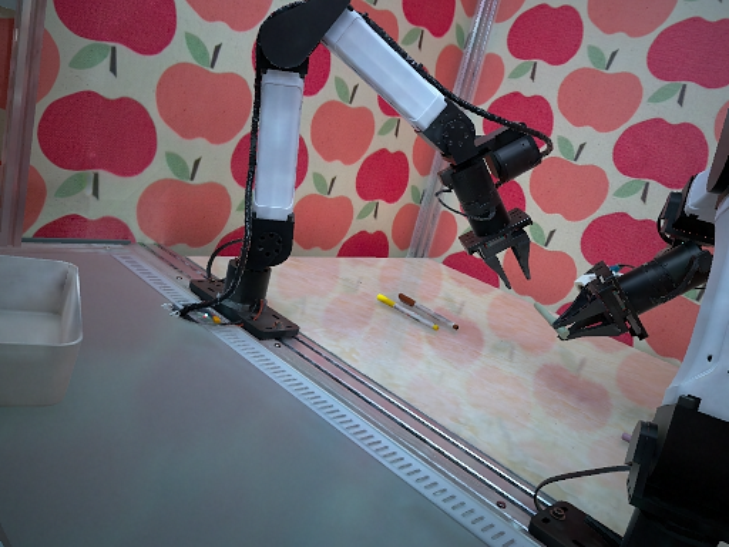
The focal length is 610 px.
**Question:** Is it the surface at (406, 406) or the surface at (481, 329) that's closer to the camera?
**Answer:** the surface at (406, 406)

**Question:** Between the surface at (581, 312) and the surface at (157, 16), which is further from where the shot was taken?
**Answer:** the surface at (157, 16)

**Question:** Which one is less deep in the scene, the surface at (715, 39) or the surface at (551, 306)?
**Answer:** the surface at (715, 39)

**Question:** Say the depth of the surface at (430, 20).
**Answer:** about 140.5 cm

